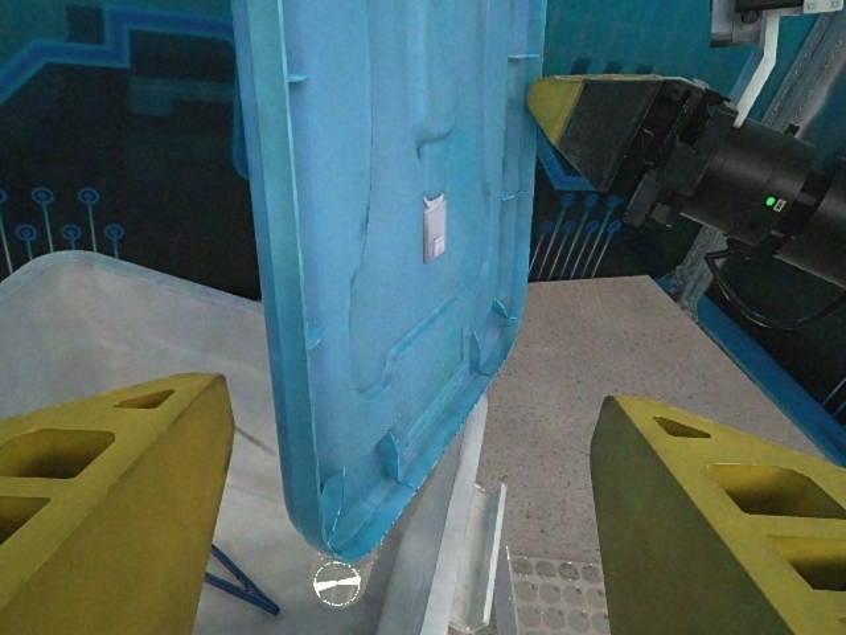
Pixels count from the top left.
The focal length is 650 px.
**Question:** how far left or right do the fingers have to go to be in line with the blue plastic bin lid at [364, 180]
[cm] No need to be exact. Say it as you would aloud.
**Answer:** Left two centimetres

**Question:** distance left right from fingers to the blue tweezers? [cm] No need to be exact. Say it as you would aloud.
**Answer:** Left fifteen centimetres

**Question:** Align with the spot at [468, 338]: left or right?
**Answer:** Right

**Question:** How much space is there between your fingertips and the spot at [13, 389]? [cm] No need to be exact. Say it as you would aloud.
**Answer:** Forty-four centimetres

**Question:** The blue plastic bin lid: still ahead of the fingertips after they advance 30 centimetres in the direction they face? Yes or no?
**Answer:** No

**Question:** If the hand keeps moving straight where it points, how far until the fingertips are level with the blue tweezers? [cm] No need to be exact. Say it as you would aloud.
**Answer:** Nineteen centimetres

